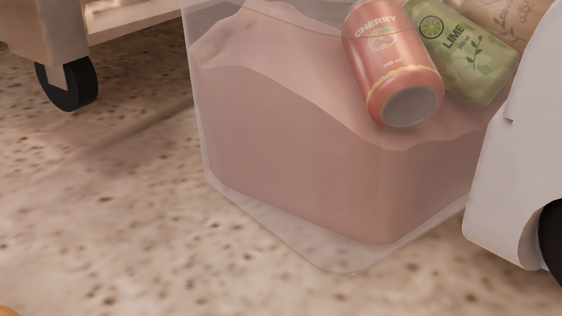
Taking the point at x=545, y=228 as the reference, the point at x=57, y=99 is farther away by 35.1cm.
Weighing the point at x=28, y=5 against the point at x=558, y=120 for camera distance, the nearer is the point at x=558, y=120.
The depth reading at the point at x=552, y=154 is 40.9cm.
